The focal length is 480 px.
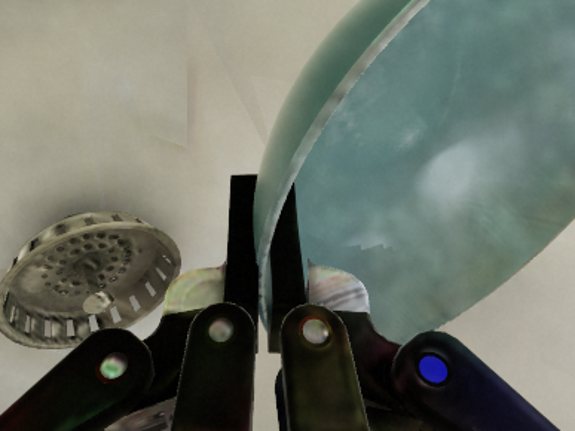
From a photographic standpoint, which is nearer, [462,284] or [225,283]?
[225,283]

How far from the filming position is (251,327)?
0.295ft

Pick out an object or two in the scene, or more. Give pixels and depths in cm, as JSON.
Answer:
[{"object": "sink strainer", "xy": [58, 272], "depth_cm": 22.6}, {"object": "large teal bowl", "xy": [424, 89], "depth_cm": 16.0}]

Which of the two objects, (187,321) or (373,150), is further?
(373,150)

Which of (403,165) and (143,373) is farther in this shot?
(403,165)

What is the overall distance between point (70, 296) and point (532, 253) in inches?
8.21

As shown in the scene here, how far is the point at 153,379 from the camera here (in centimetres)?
8.7

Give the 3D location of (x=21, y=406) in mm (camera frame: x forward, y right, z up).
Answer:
(77, -43, -30)

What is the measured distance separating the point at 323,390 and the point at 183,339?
1.10 inches

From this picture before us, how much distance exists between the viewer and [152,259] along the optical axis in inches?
9.94

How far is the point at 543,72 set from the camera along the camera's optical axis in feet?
0.55

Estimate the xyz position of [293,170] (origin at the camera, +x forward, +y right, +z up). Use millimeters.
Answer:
(87, 1, 8)

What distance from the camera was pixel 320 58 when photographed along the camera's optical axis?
0.09 meters

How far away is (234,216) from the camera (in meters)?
0.11

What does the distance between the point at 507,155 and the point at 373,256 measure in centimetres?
6.4

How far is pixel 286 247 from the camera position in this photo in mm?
104

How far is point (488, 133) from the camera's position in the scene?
0.18m

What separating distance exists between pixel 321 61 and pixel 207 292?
0.170 feet
